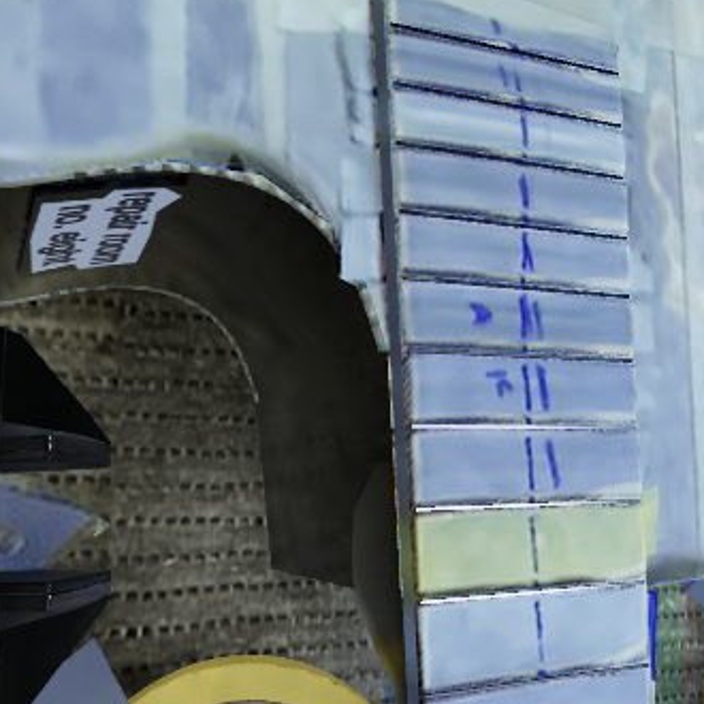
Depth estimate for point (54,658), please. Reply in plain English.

That's 0.140 metres.

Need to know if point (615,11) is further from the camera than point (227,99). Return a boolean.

true

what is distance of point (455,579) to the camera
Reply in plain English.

I'd say 0.147 metres.

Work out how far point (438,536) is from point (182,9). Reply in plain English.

Roughly 0.103 metres in a straight line.

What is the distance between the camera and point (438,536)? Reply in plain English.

That's 0.147 metres.

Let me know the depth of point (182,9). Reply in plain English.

The depth is 0.151 metres.

